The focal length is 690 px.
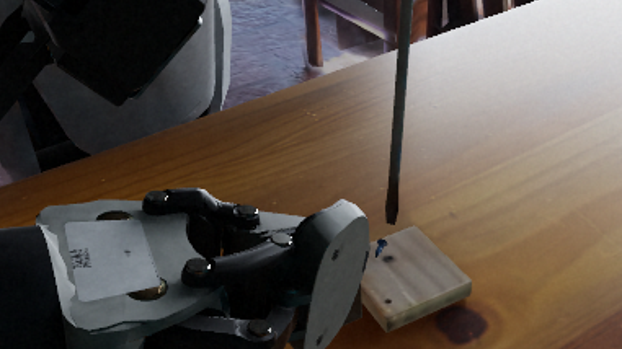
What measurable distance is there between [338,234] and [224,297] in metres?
0.044

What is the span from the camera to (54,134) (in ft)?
2.123

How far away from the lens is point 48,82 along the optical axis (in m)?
0.569

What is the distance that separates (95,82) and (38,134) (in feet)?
1.633

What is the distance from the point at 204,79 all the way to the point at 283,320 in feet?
1.470

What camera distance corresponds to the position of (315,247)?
0.238 m

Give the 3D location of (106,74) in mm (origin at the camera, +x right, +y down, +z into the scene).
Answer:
(-51, -25, 179)

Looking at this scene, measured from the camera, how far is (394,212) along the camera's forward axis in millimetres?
363

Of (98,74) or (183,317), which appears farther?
(183,317)

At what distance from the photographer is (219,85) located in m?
0.738

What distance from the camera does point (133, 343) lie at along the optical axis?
0.666 feet

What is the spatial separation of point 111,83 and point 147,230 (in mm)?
74

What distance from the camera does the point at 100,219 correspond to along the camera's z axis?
0.246m

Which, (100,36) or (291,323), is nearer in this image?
(100,36)

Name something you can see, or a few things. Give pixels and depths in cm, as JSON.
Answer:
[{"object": "small square wooden block", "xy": [410, 271], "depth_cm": 34.9}]

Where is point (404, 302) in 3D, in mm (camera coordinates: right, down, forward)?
(45, 62, 331)

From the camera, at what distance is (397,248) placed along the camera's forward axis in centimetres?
36.4

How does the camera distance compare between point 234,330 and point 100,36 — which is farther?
point 234,330
